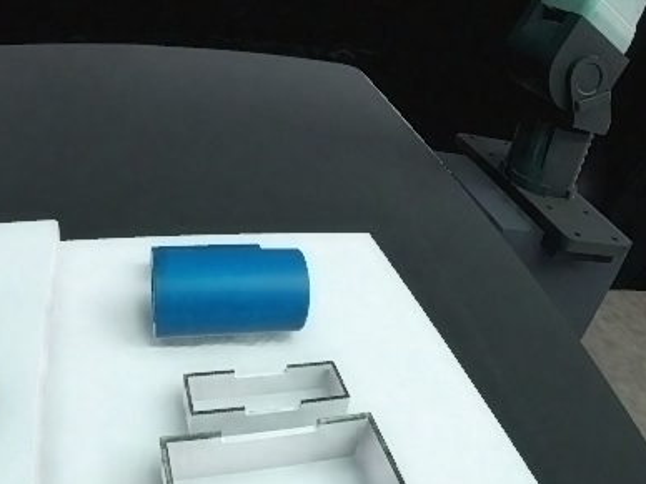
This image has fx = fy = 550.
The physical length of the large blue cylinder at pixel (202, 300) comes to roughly 0.059 metres.
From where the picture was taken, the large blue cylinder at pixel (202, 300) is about 0.193 metres away.
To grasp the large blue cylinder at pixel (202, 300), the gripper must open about 0.032 metres.
